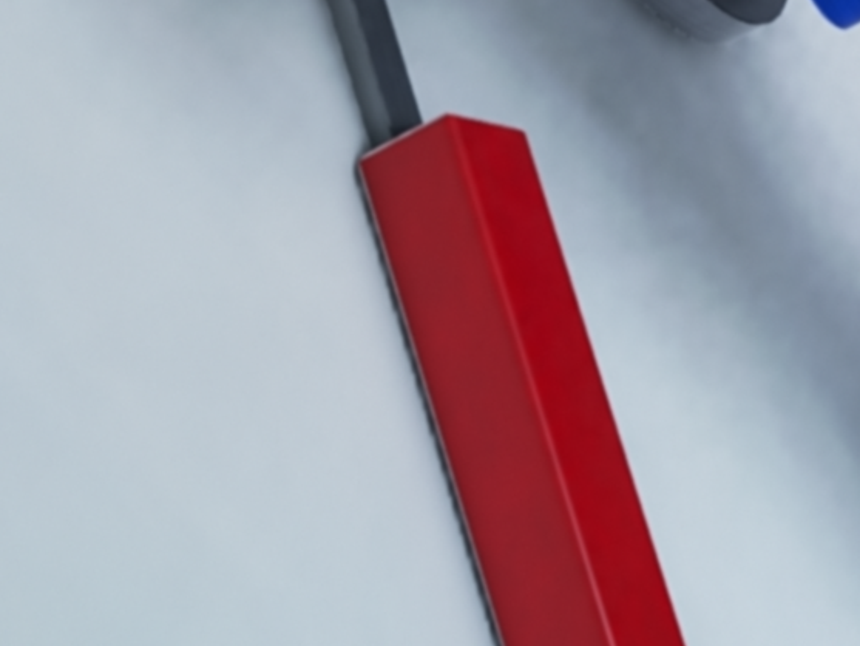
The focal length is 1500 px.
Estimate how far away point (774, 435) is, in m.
0.27
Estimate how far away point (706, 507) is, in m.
0.24
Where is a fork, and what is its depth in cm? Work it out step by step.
Pixel: (507, 407)
Edges: (400, 307), (561, 248)
Apparent size = sqrt((561 - 400)**2 + (307 - 248)**2) = 171 px
True size ~ 2.2 cm
Depth = focal length * true size / apparent size = 1500 * 2.2 / 171 = 19.3 cm
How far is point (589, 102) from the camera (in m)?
0.25
